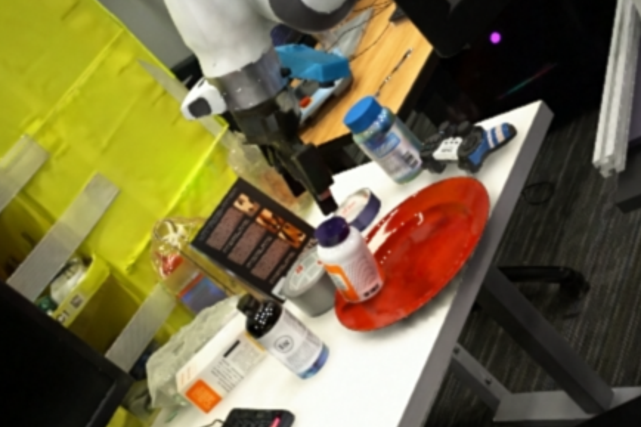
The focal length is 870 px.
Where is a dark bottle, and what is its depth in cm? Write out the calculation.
Pixel: (290, 353)
Endpoints: (257, 312), (321, 369)
Span in the image = sqrt((321 - 257)**2 + (369 - 312)**2) = 86 px
Real span ~ 11.6 cm
Distance = focal length * real span / span in the image = 870 * 11.6 / 86 = 117.3 cm
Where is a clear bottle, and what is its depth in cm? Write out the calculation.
Pixel: (377, 141)
Endpoints: (372, 125), (419, 174)
Span in the image = sqrt((419 - 372)**2 + (174 - 125)**2) = 68 px
Real span ~ 10.7 cm
Distance = focal length * real span / span in the image = 870 * 10.7 / 68 = 136.9 cm
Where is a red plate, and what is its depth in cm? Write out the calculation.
Pixel: (446, 238)
Endpoints: (341, 324), (482, 183)
Span in the image = sqrt((482 - 341)**2 + (324 - 183)**2) = 199 px
Real span ~ 26.0 cm
Distance = focal length * real span / span in the image = 870 * 26.0 / 199 = 113.7 cm
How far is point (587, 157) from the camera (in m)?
2.46
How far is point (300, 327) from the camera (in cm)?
113.3
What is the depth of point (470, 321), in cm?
232.1
